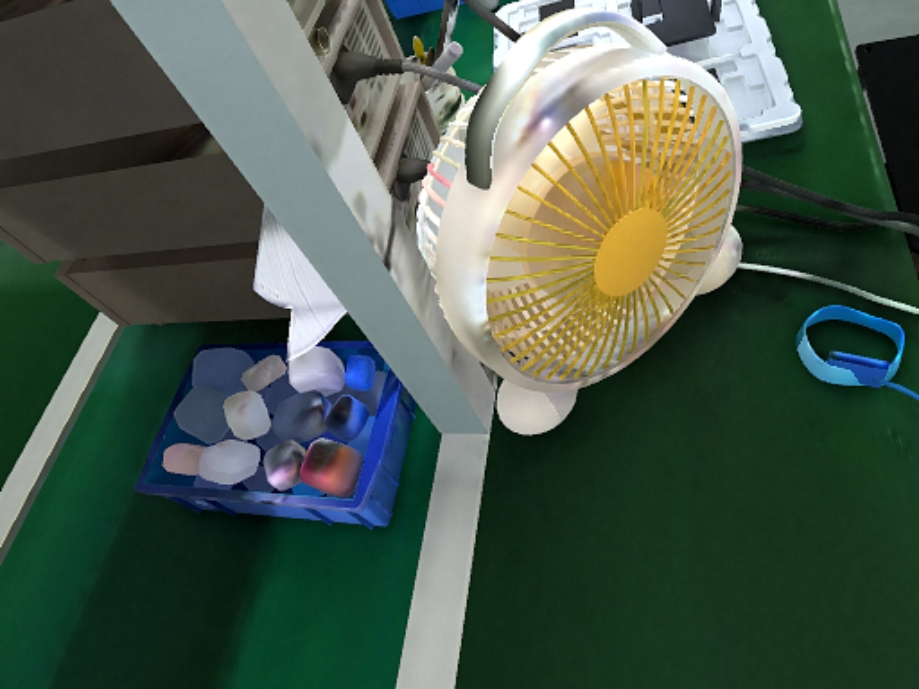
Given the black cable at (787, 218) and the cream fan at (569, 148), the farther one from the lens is the black cable.
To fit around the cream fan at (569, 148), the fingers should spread 8.0 in.
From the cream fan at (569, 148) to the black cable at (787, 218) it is 9.2 in.
